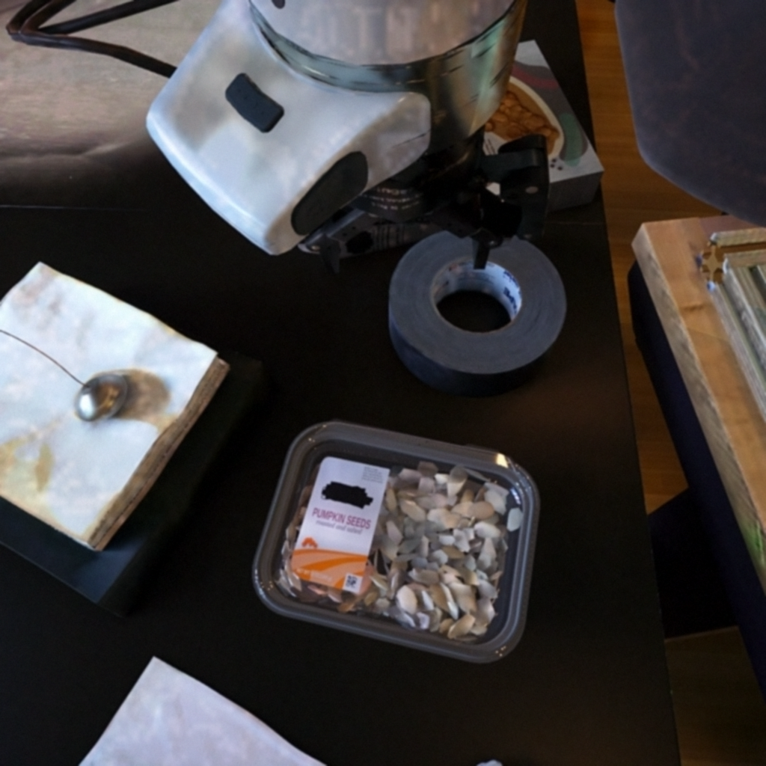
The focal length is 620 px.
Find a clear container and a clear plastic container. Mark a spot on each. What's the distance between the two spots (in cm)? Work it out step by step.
Clear container: at (348, 519), depth ≈ 43.6 cm
Clear plastic container: at (407, 438), depth ≈ 46.3 cm
Difference across the image ≈ 6.9 cm
Depth difference = 46.3 - 43.6 = 2.7 cm
Total distance = sqrt(difference across the image^2 + depth difference^2) = sqrt(6.9^2 + 2.7^2) = 7.4 cm
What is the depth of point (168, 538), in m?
0.486
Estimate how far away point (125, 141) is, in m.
0.697
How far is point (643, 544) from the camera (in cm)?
49.2
